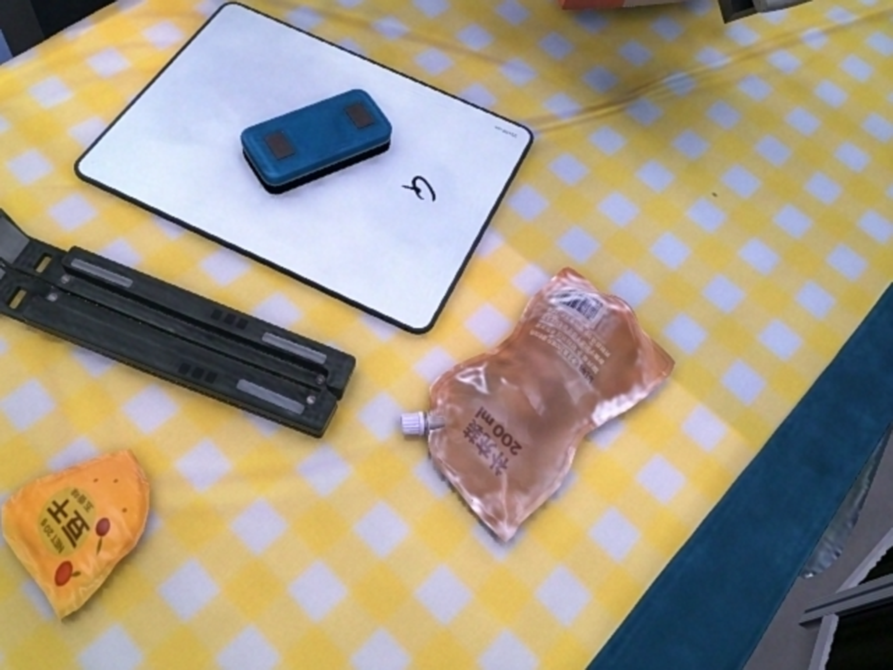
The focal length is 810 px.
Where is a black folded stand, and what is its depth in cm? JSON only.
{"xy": [309, 399], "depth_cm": 54.0}
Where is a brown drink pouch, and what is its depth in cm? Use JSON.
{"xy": [491, 455], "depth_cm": 53.6}
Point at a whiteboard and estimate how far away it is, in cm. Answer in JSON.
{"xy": [175, 166], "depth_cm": 62.7}
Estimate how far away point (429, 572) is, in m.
0.511
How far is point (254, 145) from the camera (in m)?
0.620
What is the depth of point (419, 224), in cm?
63.1
